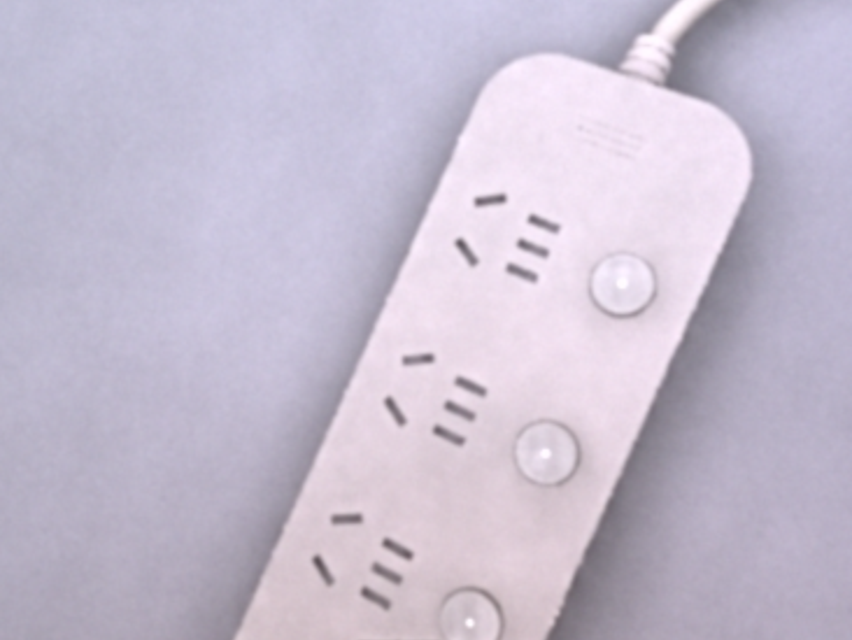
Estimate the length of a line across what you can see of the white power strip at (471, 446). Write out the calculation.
Actual span ≈ 6.6 cm
Endpoints: (346, 390), (604, 506)
Span in the image = √((604 − 346)² + (506 − 390)²) = 283 px
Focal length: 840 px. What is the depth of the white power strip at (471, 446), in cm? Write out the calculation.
Depth = focal length × actual span ÷ span in the image = 840 × 6.6 ÷ 283 = 19.6 cm
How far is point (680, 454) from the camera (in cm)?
21.8
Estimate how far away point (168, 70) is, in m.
0.266
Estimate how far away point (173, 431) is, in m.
0.253
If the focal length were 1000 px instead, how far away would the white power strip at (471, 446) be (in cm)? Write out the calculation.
Depth = focal length × actual span ÷ span in the image = 1000 × 6.6 ÷ 283 = 23.3 cm
